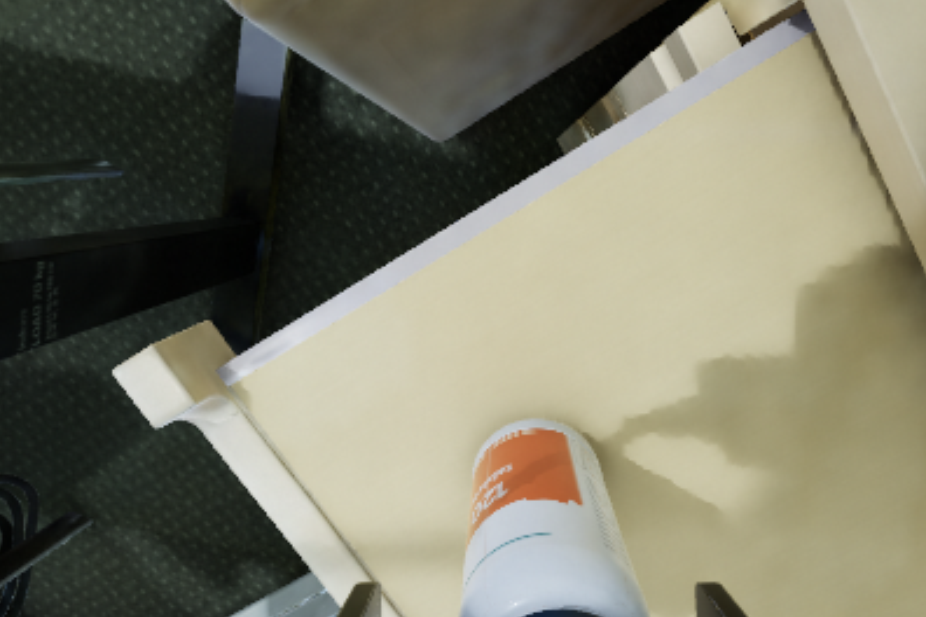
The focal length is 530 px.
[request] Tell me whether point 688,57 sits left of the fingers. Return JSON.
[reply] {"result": false}
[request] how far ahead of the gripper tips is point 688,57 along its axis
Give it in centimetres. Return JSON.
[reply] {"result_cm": 4.5}
